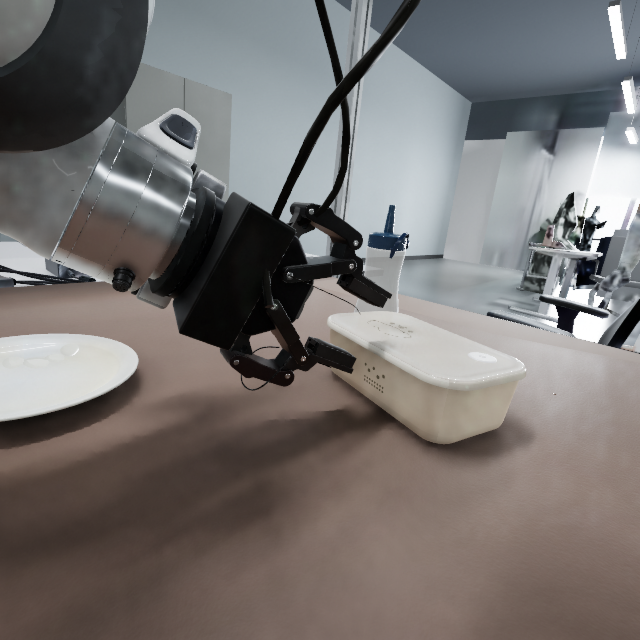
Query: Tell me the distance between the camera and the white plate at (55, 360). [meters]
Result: roughly 0.395 metres
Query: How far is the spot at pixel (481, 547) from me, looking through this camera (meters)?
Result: roughly 0.229 metres
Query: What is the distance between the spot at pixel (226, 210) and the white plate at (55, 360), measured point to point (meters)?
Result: roughly 0.286 metres
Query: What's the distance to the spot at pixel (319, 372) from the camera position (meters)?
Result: roughly 0.452 metres
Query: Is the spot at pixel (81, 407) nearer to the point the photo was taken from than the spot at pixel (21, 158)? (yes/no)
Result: no
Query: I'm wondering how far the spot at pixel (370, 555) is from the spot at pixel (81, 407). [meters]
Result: roughly 0.265 metres
